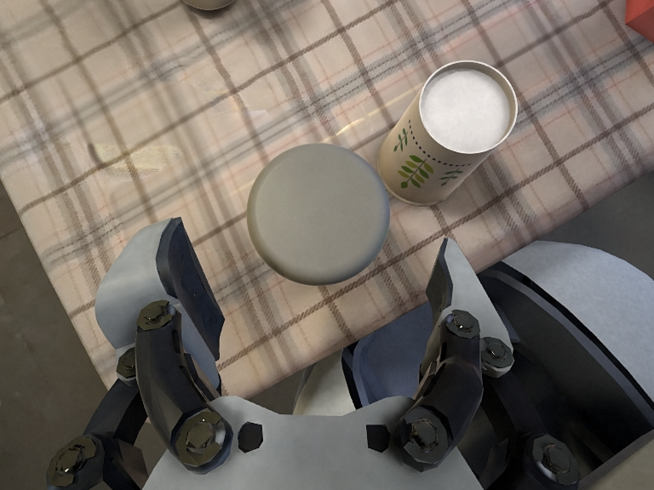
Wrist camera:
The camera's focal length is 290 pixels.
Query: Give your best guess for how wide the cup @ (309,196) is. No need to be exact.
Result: Measured across, the cup @ (309,196) comes to 7 centimeters.
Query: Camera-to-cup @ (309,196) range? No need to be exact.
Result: The cup @ (309,196) lies at roughly 13 centimeters from the camera.
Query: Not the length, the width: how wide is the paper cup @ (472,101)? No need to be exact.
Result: A grasp on the paper cup @ (472,101) requires a jaw opening of about 5 centimeters.
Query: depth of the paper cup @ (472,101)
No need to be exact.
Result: Looking through the camera, the paper cup @ (472,101) is about 16 centimeters away.
